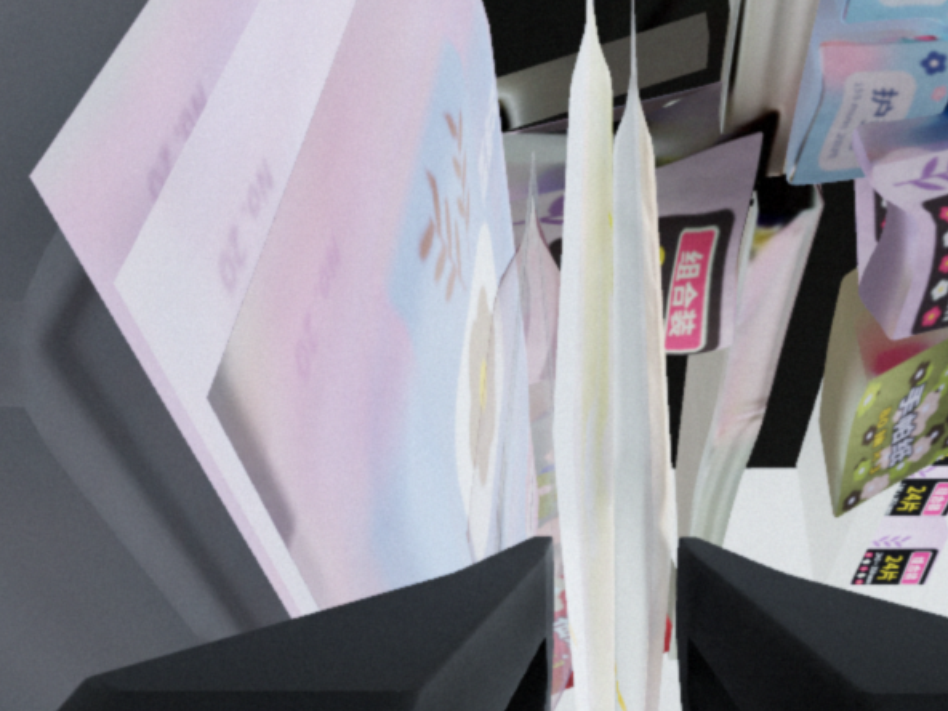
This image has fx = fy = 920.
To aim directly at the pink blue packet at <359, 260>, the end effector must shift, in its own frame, up.
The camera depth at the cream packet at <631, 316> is 21.7 cm.
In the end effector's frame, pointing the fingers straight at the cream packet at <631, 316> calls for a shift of 0.5 cm to the right and 1.2 cm up.
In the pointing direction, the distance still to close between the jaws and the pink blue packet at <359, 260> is 5.2 cm.
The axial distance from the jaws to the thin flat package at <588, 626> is 7.8 cm.
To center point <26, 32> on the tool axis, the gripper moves 10.1 cm to the left and 7.3 cm up.
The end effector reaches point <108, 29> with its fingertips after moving 8.7 cm to the left, 7.4 cm up and 5.4 cm forward.
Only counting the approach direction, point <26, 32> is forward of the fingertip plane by 5.4 cm.
